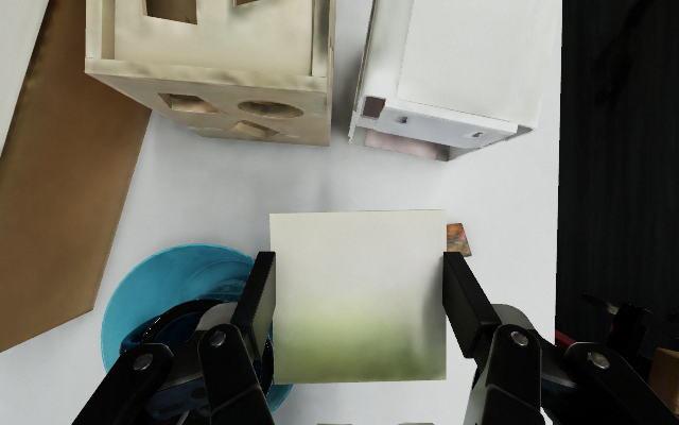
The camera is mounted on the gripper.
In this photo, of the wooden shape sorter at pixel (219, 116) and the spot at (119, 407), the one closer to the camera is the spot at (119, 407).
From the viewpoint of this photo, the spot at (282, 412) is 30.6 cm away.
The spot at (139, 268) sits 23.3 cm from the camera.
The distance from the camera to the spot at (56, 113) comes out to 20.0 cm.
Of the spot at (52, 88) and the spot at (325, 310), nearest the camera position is the spot at (325, 310).
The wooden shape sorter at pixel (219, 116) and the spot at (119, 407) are 20.4 cm apart.
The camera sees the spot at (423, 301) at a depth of 11.8 cm.
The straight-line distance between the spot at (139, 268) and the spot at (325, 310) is 20.4 cm.
